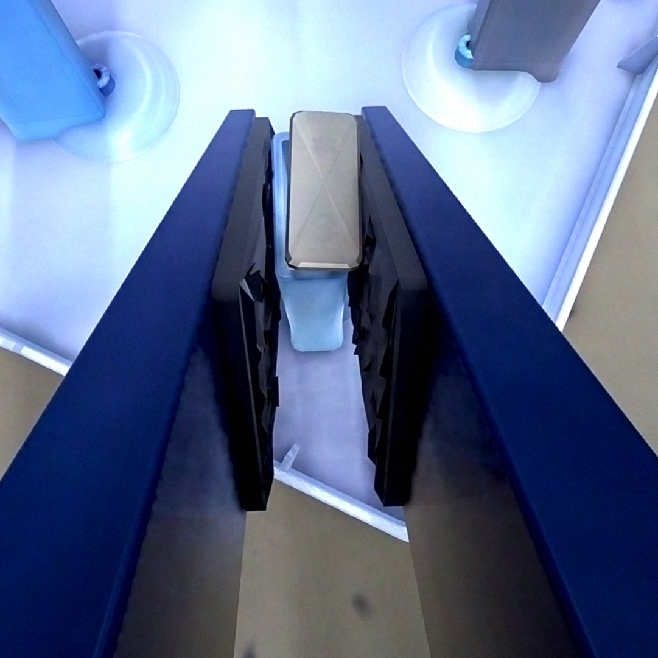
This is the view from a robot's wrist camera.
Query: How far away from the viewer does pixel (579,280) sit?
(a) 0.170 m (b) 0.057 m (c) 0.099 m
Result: c
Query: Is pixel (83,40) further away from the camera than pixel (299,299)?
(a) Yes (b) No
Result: a
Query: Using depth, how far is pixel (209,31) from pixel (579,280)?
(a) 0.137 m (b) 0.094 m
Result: b
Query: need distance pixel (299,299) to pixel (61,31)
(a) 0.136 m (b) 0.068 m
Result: b
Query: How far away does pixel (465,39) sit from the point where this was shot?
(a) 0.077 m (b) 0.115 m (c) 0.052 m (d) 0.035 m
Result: b
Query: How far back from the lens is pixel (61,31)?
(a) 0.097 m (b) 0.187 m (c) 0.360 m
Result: a
